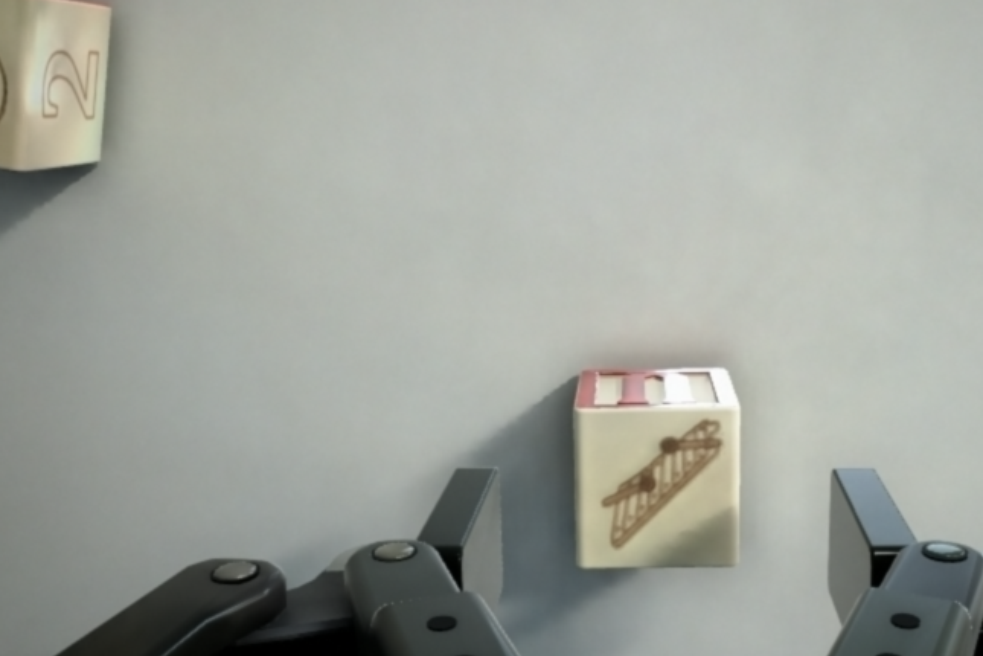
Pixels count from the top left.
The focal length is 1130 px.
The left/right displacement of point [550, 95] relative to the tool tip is 0.9 in left.
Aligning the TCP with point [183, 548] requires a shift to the left.
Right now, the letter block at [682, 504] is 0.5 in from the gripper tips.
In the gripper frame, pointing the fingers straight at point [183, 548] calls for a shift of 3.9 in left and 0.9 in down.
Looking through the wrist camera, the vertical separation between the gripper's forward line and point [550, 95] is 2.8 in up.
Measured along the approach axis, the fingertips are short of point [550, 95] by 1.6 in.
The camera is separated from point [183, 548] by 9.3 in.
